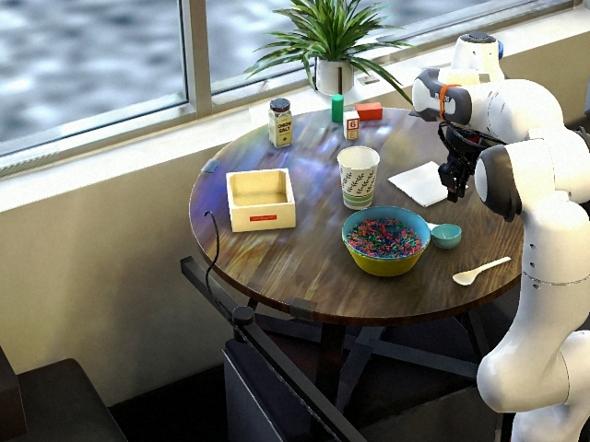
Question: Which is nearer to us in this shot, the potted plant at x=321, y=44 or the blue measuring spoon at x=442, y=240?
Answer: the blue measuring spoon

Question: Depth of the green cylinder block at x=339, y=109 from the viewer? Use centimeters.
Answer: 312 cm

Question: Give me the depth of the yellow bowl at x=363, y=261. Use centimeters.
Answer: 265 cm

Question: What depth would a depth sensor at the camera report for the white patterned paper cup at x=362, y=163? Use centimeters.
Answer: 287 cm

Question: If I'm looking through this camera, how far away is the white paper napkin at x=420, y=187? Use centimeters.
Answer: 292 cm

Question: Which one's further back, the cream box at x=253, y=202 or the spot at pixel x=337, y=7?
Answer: the spot at pixel x=337, y=7

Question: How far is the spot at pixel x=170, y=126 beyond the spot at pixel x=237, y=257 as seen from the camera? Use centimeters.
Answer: 75 cm

